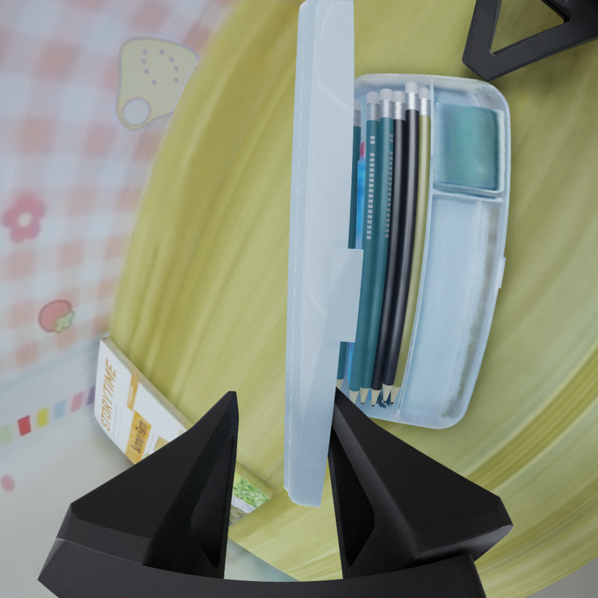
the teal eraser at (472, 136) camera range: 12.4 cm
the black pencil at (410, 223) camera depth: 14.8 cm
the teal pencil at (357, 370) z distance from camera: 17.7 cm
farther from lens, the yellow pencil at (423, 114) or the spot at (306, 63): the yellow pencil at (423, 114)
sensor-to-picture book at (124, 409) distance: 31.1 cm
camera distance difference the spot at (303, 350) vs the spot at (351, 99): 2.1 cm
